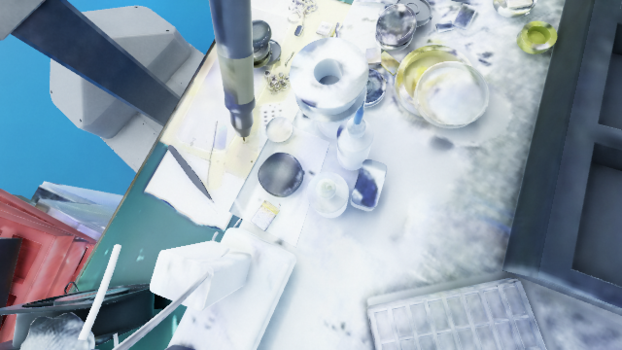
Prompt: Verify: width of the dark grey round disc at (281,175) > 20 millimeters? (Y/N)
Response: Y.

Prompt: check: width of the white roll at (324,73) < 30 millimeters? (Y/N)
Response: N.

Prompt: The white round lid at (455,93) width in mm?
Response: ~74 millimeters.

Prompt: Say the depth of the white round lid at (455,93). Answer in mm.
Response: ~274 millimeters.

